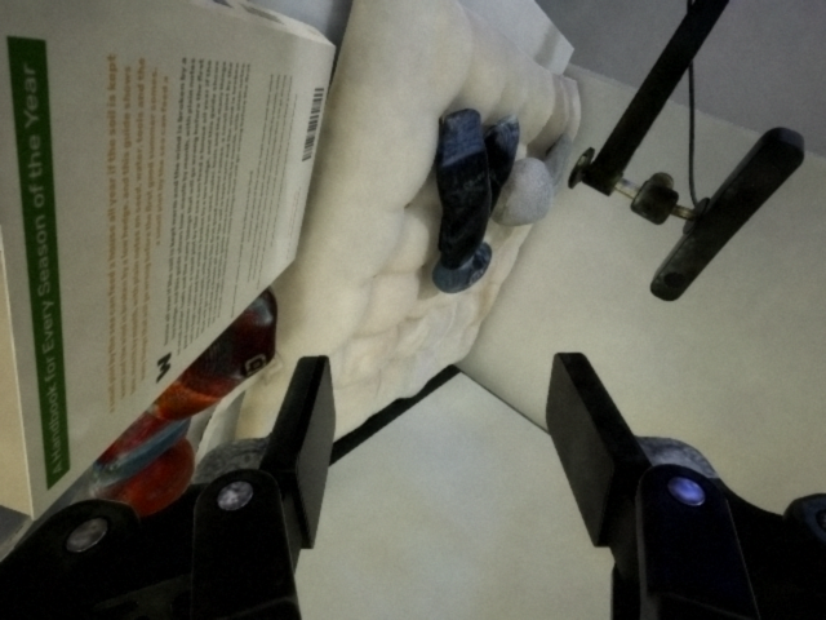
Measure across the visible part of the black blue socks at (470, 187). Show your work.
Real size ≈ 14.5 cm
Edge pixels: (453, 293), (481, 124)
Apparent size = sqrt((481 - 453)^2 + (293 - 124)^2) = 171 px
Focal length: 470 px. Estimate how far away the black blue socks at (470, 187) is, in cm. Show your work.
Depth = focal length * real size / apparent size = 470 * 14.5 / 171 = 39.9 cm
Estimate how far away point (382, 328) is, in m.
0.415
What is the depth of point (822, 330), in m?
0.517
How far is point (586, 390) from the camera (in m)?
0.096
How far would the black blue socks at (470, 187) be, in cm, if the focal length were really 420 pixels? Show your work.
Depth = focal length * real size / apparent size = 420 * 14.5 / 171 = 35.6 cm
